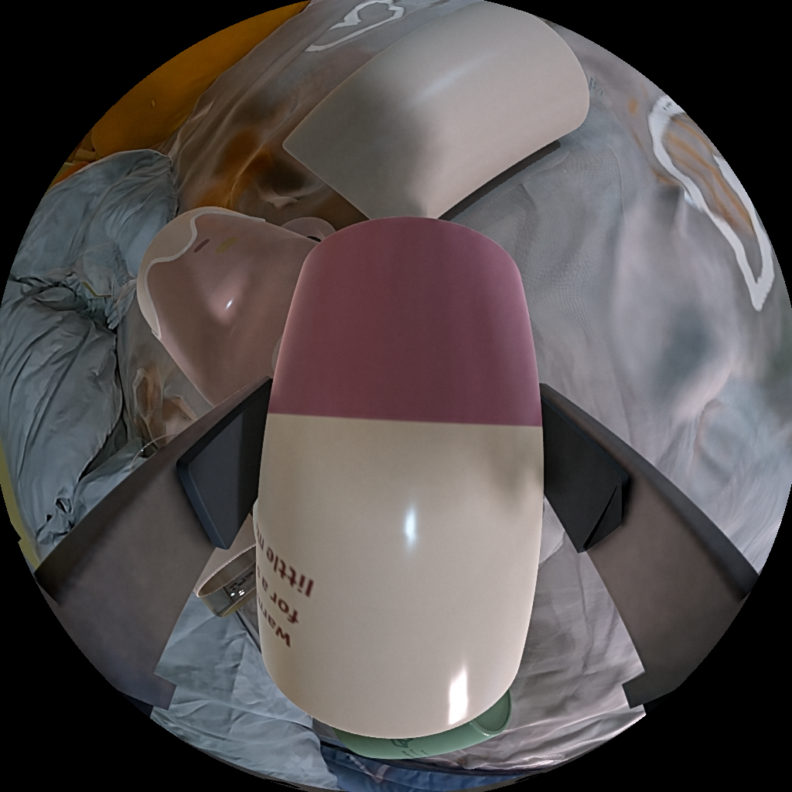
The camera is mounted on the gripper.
The off-white mug @ (457, 96), relative to the gripper: left side or right side? Reply in plain English.
Aligning the TCP with the off-white mug @ (457, 96) requires a shift to the right.

In the wrist-mounted camera's picture, how far above or below the tool's aim does the off-white mug @ (457, 96) appear? Report lengths in centimetres. Reply in plain English.
In the gripper's frame, the off-white mug @ (457, 96) sits relative to its pointing line, up or down, at 10 cm up.

How far in front of the tool tip does the off-white mug @ (457, 96) sit along the approach axis, ignoring sideways offset? Report lengths in centimetres. Reply in plain English.
The approach depth from the fingertips to the off-white mug @ (457, 96) is about 1 cm.

